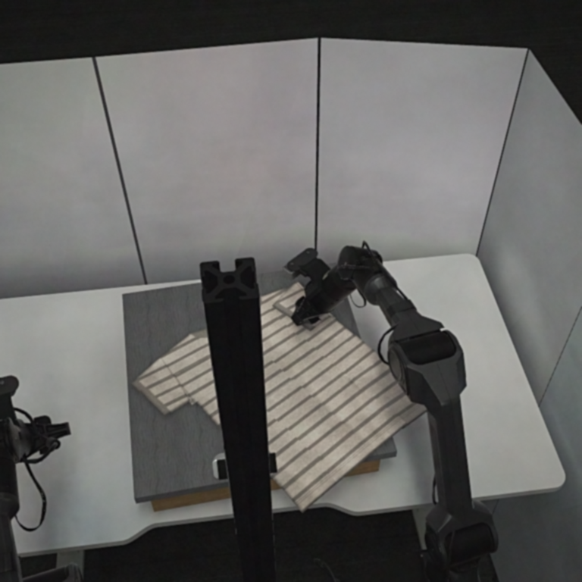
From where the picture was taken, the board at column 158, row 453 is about 1.31 m away.
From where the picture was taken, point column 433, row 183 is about 1.63 m away.
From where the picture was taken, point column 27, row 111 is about 1.43 m away.
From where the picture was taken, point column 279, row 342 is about 1.47 m away.
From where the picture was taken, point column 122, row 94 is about 1.43 m away.
